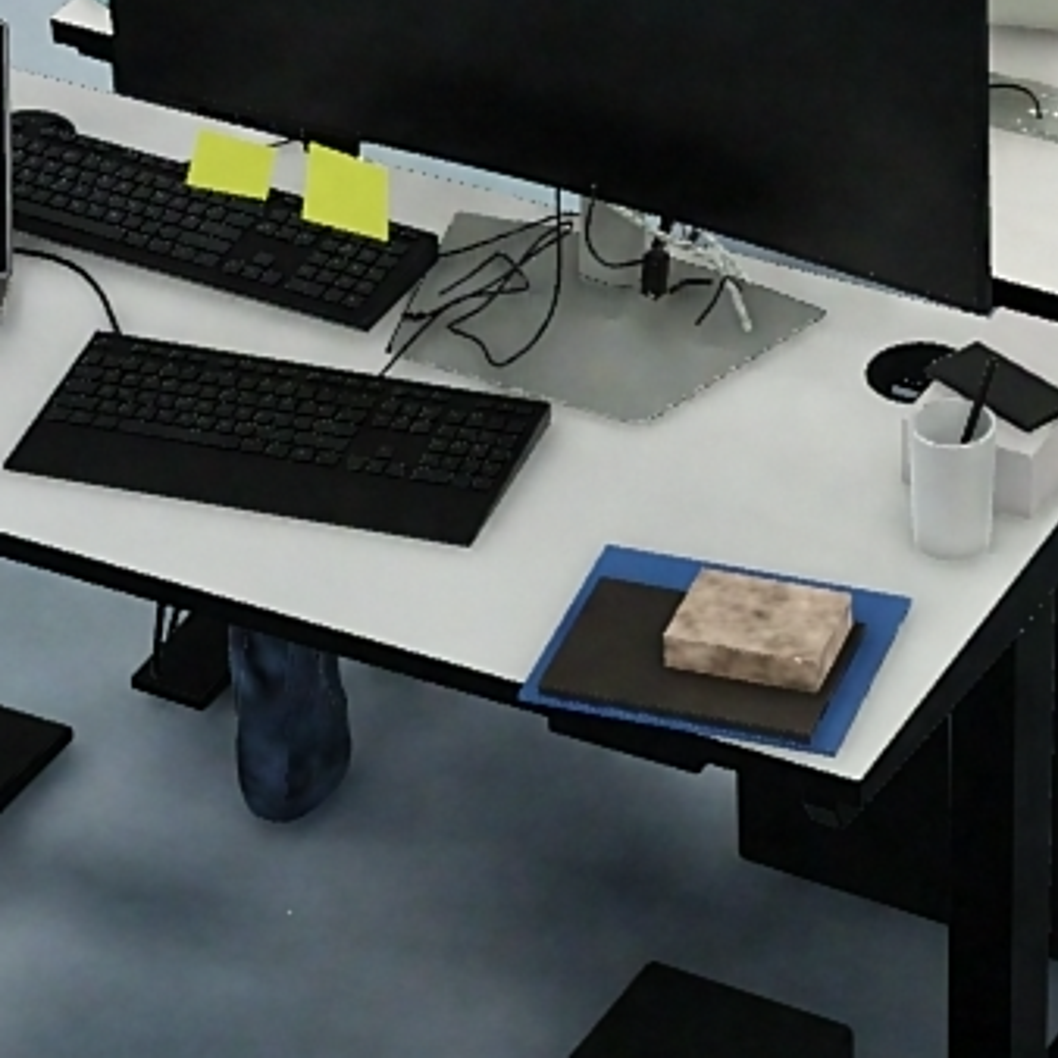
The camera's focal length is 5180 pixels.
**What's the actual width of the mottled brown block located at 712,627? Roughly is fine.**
13 centimetres

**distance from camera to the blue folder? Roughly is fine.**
402 centimetres

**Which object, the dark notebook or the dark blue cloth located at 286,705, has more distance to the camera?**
the dark blue cloth

